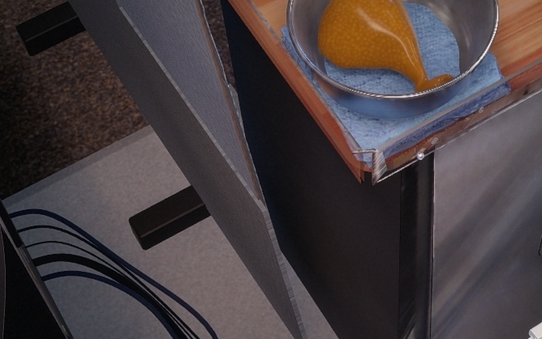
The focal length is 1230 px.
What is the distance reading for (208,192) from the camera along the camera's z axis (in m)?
1.166

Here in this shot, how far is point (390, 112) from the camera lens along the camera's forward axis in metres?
0.679

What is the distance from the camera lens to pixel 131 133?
4.436 ft

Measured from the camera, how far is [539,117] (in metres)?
0.782

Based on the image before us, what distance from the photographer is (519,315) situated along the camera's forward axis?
106.3 centimetres

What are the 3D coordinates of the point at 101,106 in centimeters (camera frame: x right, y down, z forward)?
(-18.9, -7.0, 137.4)

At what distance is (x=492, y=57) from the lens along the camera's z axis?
2.331ft

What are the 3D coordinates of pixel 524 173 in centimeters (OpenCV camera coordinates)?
(17.3, 0.2, 83.9)

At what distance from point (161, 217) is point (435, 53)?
591mm

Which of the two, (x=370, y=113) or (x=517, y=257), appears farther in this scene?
(x=517, y=257)

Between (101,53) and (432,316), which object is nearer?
(432,316)

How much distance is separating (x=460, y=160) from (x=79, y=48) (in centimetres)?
73.4

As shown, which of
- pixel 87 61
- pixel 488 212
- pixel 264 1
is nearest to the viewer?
pixel 264 1

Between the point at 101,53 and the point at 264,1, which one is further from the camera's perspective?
the point at 101,53

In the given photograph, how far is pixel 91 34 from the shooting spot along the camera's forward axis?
138.2 centimetres

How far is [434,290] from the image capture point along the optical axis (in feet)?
3.074

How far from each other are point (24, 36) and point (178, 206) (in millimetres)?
297

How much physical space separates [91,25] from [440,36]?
0.670 m

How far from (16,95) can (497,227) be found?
2.251 ft

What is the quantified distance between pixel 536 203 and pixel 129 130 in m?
0.586

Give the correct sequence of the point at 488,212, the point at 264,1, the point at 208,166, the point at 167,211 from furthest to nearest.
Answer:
the point at 167,211, the point at 208,166, the point at 488,212, the point at 264,1

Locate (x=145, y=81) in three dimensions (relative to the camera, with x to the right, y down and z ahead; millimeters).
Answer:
(-116, -81, 1135)

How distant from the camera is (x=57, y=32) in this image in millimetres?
1407
